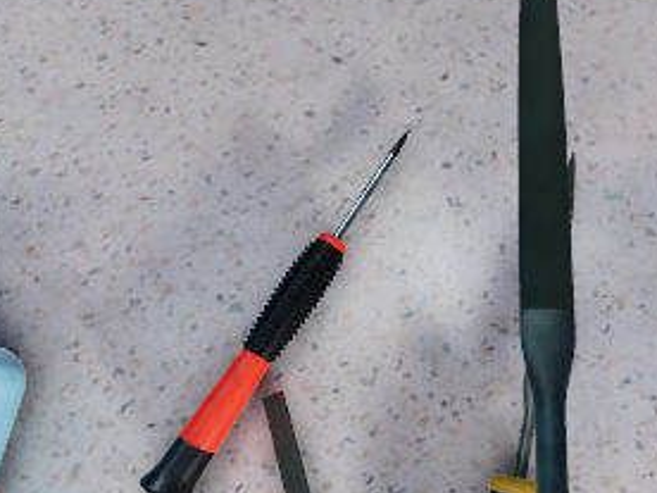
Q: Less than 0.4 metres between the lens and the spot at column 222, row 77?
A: yes
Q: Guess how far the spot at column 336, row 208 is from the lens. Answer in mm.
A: 208 millimetres
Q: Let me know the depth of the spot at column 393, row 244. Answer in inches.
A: 7.7 inches
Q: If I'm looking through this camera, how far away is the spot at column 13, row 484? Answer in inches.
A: 7.9 inches
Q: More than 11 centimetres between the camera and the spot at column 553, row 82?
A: no
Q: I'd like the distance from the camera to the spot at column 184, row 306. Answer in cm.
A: 20.9 centimetres
